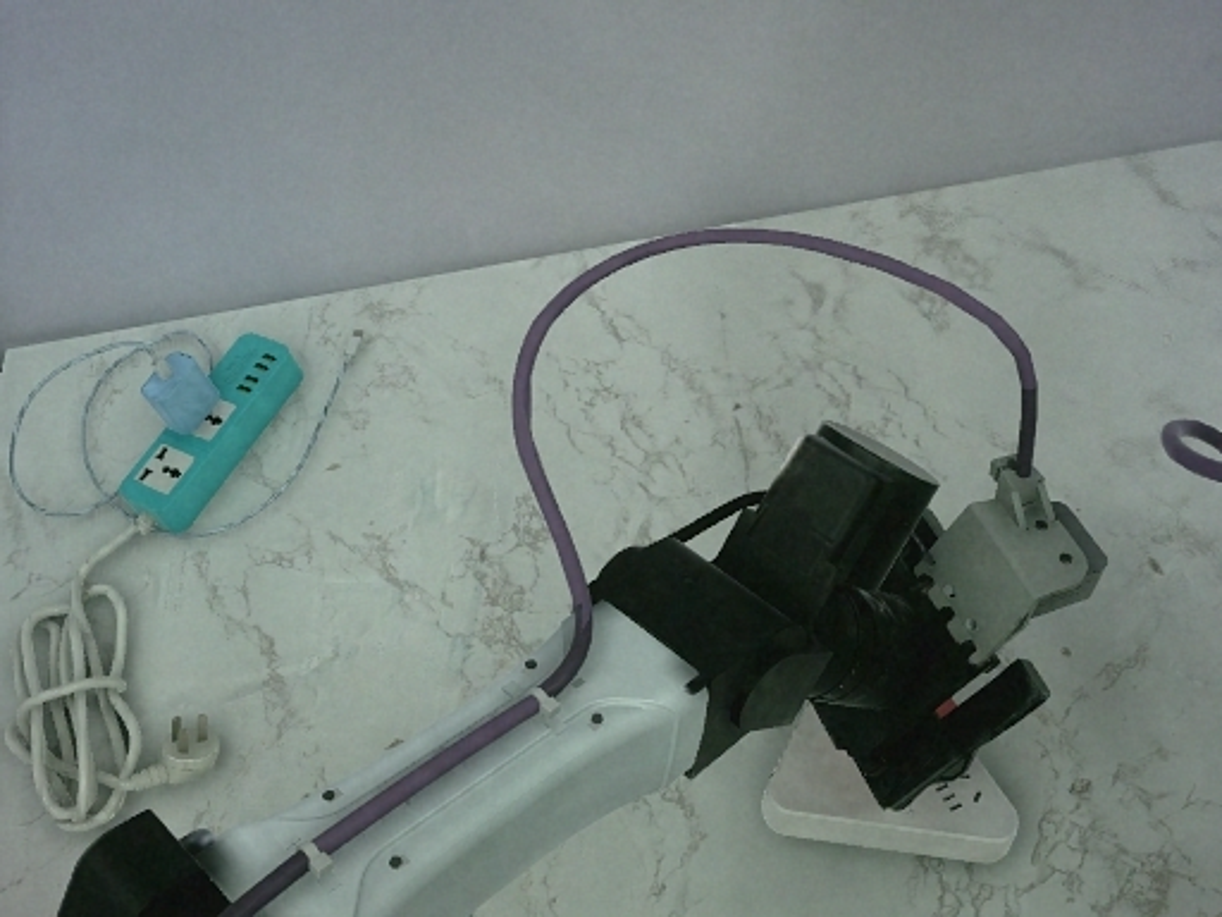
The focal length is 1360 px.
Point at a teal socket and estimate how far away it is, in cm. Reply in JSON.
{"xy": [158, 493], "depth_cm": 96.7}
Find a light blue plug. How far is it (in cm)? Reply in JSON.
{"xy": [182, 390], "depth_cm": 96.8}
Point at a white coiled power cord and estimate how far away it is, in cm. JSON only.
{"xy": [72, 595], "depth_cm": 93.9}
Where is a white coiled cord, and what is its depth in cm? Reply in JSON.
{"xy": [194, 743], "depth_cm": 86.4}
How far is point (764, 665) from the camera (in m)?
0.52
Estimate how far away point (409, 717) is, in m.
0.87
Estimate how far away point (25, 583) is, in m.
0.98
